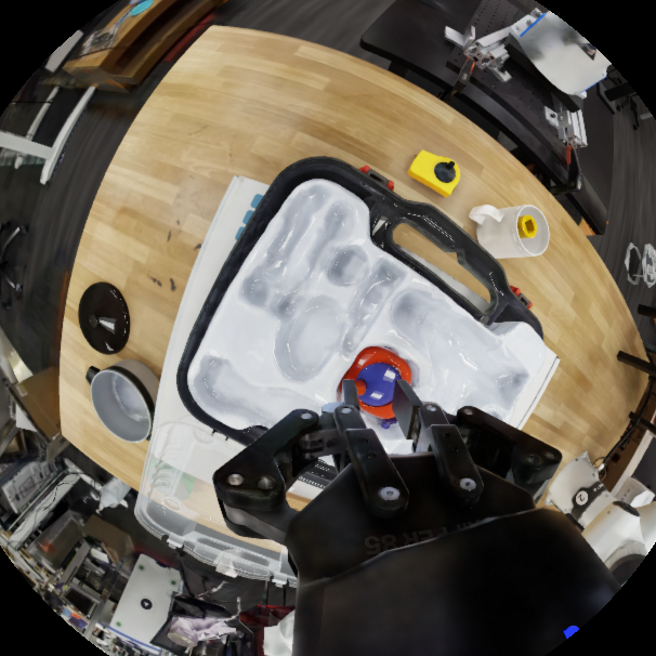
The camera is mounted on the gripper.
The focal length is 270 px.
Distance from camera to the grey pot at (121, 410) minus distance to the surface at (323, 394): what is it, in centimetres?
15.6 cm

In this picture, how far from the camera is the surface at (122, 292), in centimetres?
32.2 cm

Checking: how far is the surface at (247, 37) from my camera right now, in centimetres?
23.8 cm

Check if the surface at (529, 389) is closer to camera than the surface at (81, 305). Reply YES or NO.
YES

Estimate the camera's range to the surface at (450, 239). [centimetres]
19.0 cm

